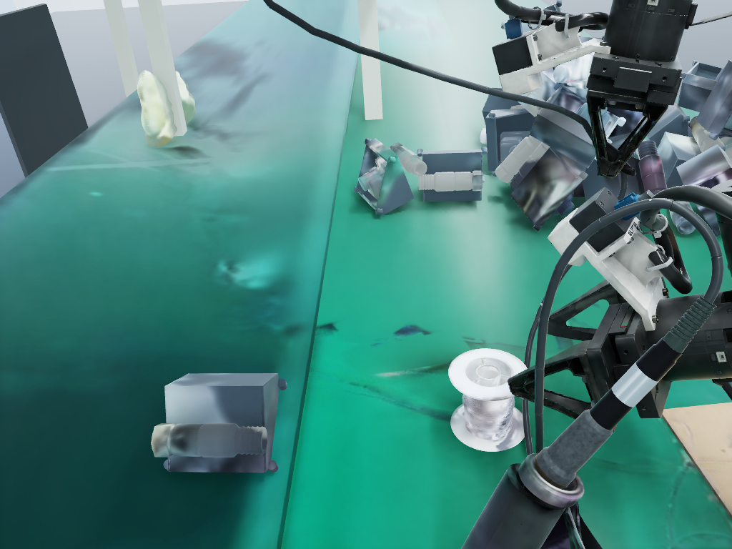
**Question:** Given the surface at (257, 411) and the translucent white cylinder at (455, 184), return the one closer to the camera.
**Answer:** the surface at (257, 411)

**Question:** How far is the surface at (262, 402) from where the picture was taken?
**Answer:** 56.8 cm

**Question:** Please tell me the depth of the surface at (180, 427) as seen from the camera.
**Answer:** 54.8 cm

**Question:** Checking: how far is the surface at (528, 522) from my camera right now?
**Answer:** 38.6 cm

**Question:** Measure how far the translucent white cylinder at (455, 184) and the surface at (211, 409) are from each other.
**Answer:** 51.9 cm

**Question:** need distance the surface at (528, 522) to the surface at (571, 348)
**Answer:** 12.5 cm

